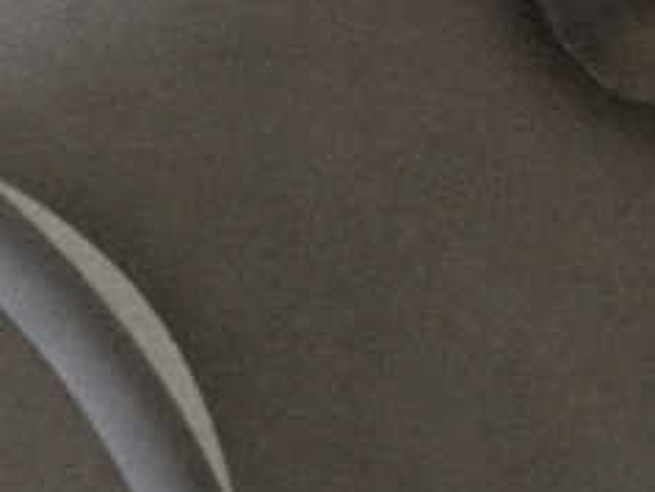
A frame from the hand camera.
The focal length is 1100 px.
Input: Quick one: depth of the spot at pixel (399,313)?
Output: Estimated at 13.8 centimeters.
Input: From this vantage point, how far off is the spot at pixel (468,145)?
Output: It's roughly 13.7 centimeters from the lens.
Input: From where this photo was taken, how far away is the spot at pixel (31,192)?
Output: That's 13.4 centimeters.
Input: How far into the scene is the spot at pixel (556,324), counting from the camera?
Output: 13.9 centimeters from the camera.
Input: Estimate the camera's range to the spot at pixel (40,134).
Output: Approximately 13.4 centimeters.
Input: Depth of the spot at pixel (501,189) from the viewer?
Output: Close to 13.8 centimeters.
